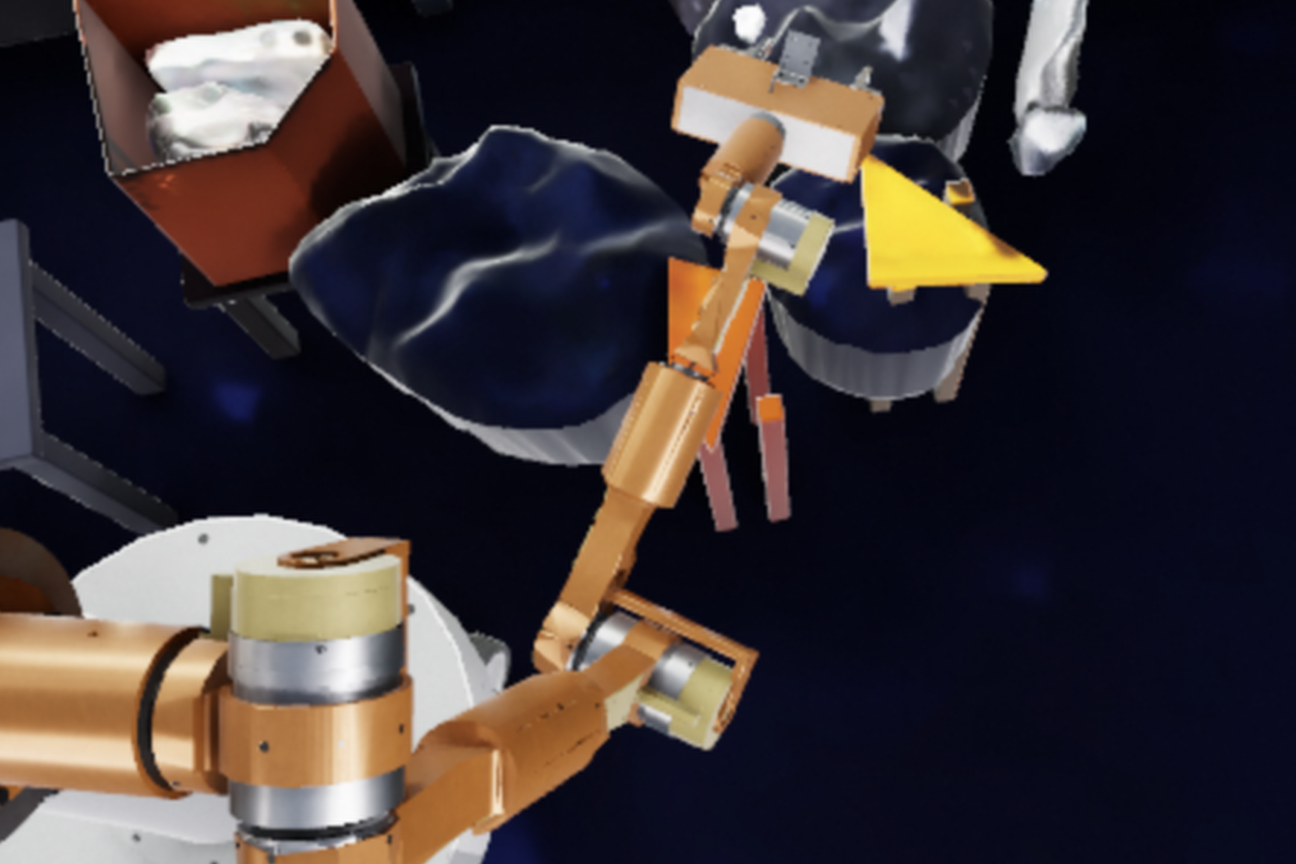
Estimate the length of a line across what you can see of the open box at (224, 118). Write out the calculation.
Actual size ~ 35.8 cm
Edge pixels: (102, 144), (396, 84)
Size in pixels = sqrt((396 - 102)**2 + (144 - 84)**2) = 300 px
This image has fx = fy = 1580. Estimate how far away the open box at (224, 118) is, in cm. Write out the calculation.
Depth = focal length * actual size / size in pixels = 1580 * 35.8 / 300 = 188.5 cm
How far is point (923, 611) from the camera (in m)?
2.071
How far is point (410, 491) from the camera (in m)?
2.108
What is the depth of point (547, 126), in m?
2.286
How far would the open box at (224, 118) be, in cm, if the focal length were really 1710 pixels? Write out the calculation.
Depth = focal length * actual size / size in pixels = 1710 * 35.8 / 300 = 204.1 cm
